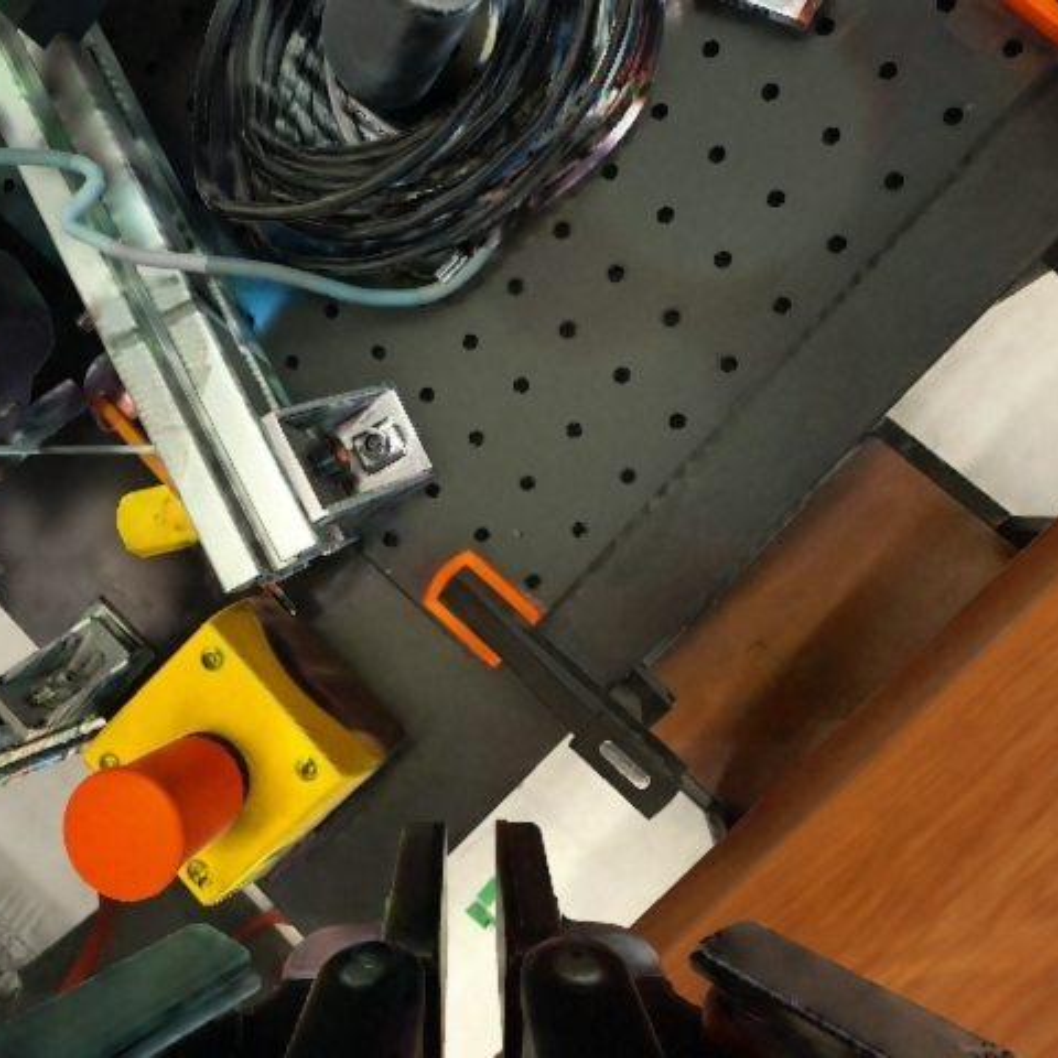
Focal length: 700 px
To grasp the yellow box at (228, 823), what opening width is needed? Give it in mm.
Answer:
108 mm
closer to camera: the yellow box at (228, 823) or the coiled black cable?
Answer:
the yellow box
